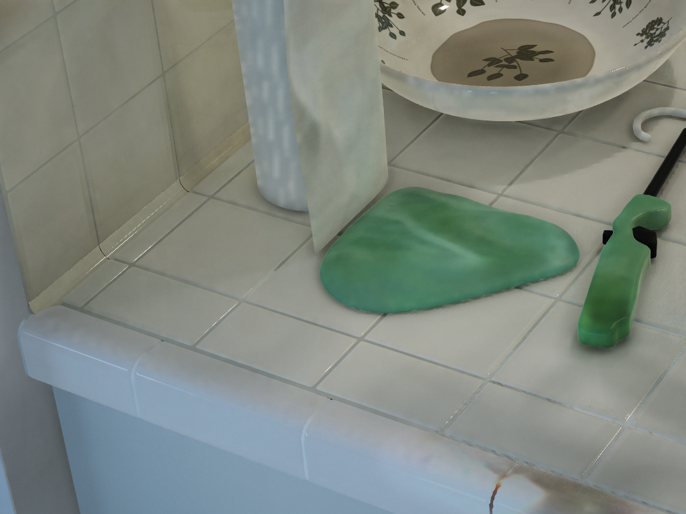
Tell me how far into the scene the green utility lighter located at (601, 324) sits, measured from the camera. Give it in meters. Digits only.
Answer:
1.40
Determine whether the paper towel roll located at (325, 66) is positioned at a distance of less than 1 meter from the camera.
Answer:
No
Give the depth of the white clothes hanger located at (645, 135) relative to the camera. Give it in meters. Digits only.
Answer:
1.64
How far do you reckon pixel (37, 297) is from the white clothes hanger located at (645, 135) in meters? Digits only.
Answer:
0.54
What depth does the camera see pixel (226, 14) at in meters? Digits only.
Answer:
1.63
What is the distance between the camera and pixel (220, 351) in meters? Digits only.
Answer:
1.45
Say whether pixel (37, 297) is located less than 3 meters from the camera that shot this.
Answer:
Yes
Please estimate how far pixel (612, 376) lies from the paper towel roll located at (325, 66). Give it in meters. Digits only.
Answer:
0.33
